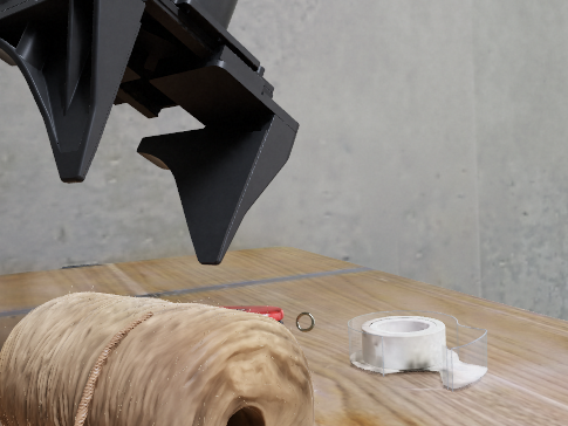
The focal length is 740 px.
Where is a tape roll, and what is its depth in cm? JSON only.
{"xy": [435, 331], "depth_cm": 37.8}
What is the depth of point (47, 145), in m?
0.800
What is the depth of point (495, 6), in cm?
100.0
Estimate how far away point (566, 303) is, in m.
1.077
